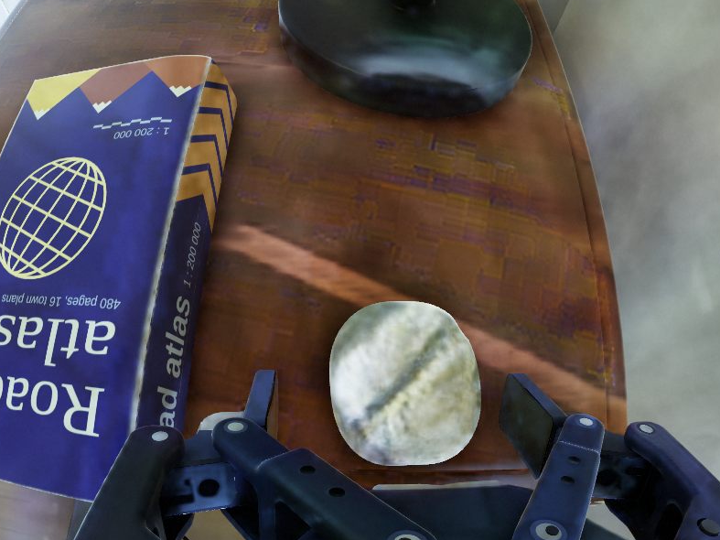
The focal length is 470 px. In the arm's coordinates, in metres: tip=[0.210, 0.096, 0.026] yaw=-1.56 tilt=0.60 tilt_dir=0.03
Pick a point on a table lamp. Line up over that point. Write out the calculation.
Table lamp: at (334, 14)
Going straight down, the gripper lands at: (386, 390)
Offset right in the picture ≈ -0.022 m
Offset up in the picture ≈ 0.189 m
Picture right, in the arm's axes = (cos(yaw), sin(yaw)) = (cos(-1.56), sin(-1.56)) = (0.011, -1.000)
Picture up, in the arm's axes = (-sin(yaw), cos(yaw)) = (1.000, 0.011)
Move = offset right * picture right + offset up * picture up = -0.022 * (0.011, -1.000) + 0.189 * (1.000, 0.011) = (0.189, 0.024) m
Target = tip + move = (0.210, 0.096) + (0.189, 0.024) = (0.399, 0.120) m
Distance to move = sqrt(0.189^2 + 0.024^2) = 0.191 m
Already lined up (within 0.02 m)? 0.191 >= 0.02, so no
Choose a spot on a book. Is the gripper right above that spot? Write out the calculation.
Book: at (101, 168)
Going straight down, the gripper lands at: (386, 390)
Offset right in the picture ≈ -0.118 m
Offset up in the picture ≈ 0.080 m
Picture right, in the arm's axes = (cos(yaw), sin(yaw)) = (cos(-1.56), sin(-1.56)) = (0.011, -1.000)
Picture up, in the arm's axes = (-sin(yaw), cos(yaw)) = (1.000, 0.011)
Move = offset right * picture right + offset up * picture up = -0.118 * (0.011, -1.000) + 0.080 * (1.000, 0.011) = (0.079, 0.119) m
Target = tip + move = (0.210, 0.096) + (0.079, 0.119) = (0.289, 0.215) m
Distance to move = sqrt(0.079^2 + 0.119^2) = 0.143 m
Lined up (within 0.02 m)? 0.143 >= 0.02, so no
